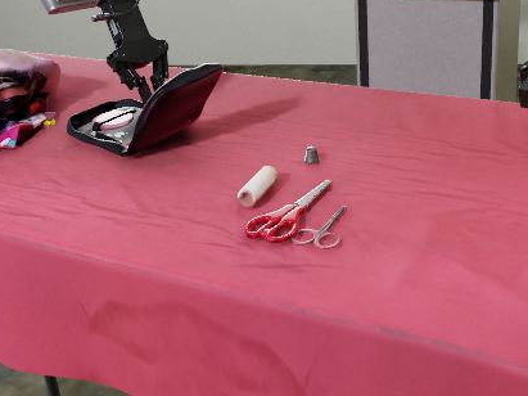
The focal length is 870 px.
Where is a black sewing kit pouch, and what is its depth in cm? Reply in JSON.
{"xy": [102, 125], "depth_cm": 118.5}
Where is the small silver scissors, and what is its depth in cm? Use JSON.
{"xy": [335, 217], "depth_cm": 90.6}
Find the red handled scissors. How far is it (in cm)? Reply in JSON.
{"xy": [292, 212], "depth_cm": 91.7}
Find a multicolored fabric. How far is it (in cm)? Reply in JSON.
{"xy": [10, 140], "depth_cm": 116.8}
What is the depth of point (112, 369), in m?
0.977
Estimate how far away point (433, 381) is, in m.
0.737
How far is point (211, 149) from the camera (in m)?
1.100
